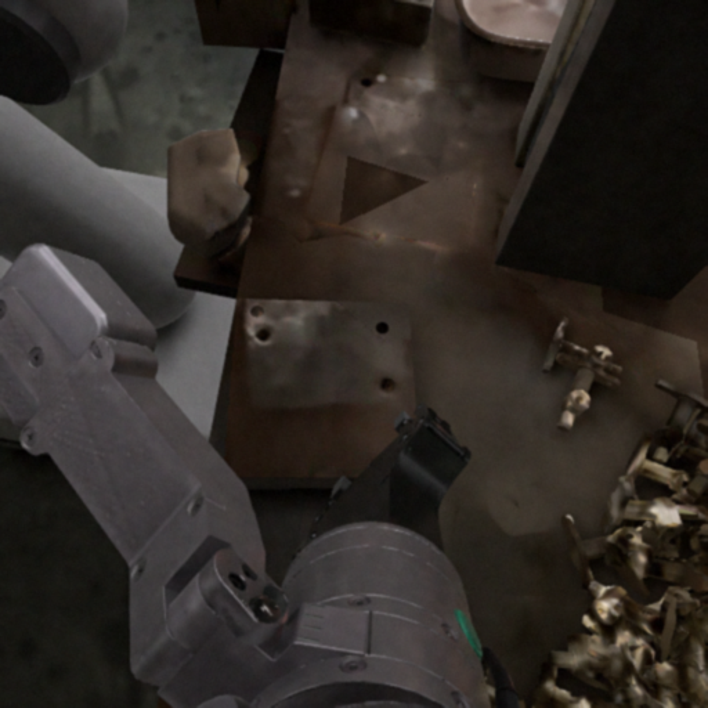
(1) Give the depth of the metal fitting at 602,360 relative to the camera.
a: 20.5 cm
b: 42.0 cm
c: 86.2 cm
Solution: b
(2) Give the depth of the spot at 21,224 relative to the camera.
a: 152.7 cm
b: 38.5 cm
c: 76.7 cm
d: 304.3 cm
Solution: c
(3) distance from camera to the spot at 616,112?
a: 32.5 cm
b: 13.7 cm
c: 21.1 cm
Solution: a
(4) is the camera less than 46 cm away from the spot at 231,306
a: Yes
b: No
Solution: b
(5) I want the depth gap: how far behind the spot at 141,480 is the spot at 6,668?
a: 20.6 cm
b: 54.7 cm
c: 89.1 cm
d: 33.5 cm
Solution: c
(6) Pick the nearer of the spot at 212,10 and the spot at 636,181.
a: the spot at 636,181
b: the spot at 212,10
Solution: a
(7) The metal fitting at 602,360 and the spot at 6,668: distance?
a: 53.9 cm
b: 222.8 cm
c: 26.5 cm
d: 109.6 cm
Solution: d
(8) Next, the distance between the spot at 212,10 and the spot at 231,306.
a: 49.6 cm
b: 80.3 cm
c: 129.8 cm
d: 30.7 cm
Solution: a
